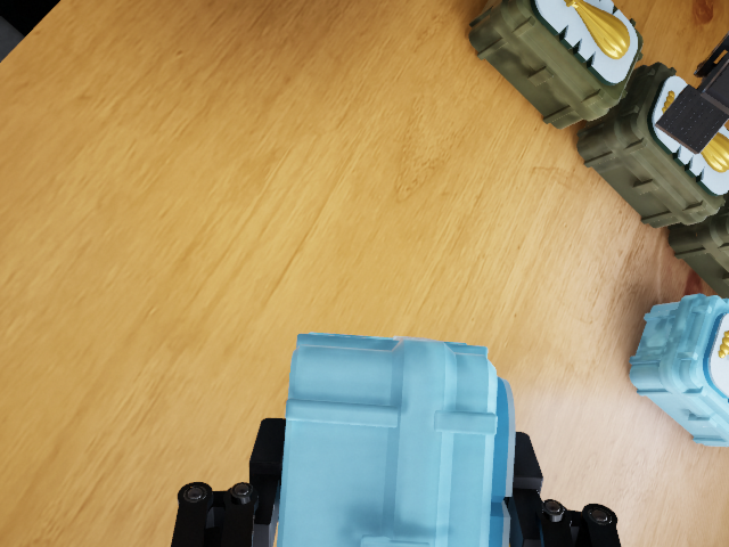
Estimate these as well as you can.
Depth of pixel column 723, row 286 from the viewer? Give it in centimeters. Roughly 50.6 centimeters.
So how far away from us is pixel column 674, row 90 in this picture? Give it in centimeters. Roughly 44.5 centimeters.
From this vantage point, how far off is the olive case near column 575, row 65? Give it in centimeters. Roughly 41.2 centimeters.
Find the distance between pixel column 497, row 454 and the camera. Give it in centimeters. Roughly 16.3 centimeters.
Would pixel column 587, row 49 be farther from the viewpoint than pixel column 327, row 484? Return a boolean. True
